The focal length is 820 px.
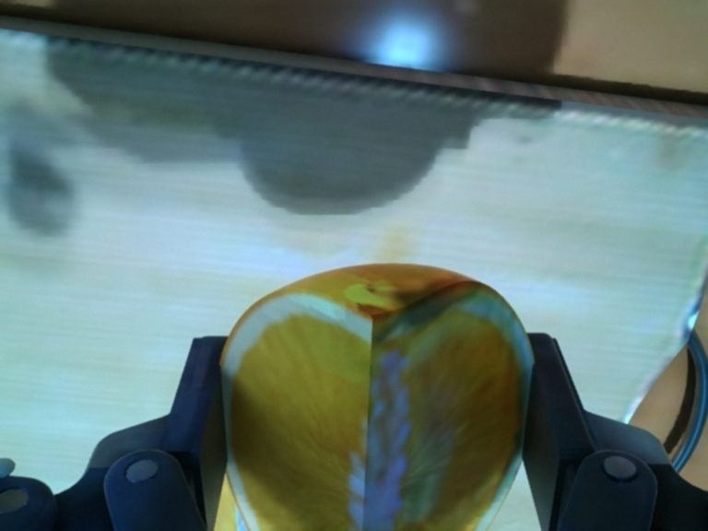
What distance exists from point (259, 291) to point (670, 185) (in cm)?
13.6

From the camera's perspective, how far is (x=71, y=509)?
127 mm

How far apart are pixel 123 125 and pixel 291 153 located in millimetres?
51

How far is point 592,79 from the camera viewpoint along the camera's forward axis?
25.7cm

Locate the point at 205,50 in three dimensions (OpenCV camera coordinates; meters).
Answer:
(-0.044, -0.063, 0.241)

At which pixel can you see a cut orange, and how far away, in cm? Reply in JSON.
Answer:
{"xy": [375, 443], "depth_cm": 13.4}

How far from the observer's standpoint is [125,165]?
252 mm

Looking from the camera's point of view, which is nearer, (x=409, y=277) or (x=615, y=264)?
(x=409, y=277)

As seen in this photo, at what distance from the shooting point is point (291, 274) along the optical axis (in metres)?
0.27

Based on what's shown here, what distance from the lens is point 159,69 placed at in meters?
0.24

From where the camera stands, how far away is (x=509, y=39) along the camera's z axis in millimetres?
251

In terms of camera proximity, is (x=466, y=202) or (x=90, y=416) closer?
(x=466, y=202)

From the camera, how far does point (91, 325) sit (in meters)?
0.28

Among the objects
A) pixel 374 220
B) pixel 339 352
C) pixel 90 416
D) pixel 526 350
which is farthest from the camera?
pixel 90 416

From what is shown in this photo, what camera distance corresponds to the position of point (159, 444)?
14.0cm

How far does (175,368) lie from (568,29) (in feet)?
0.56

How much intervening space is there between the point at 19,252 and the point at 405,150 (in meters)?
0.13

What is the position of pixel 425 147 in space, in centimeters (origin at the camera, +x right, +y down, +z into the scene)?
(2.2, -3.6, 25.0)
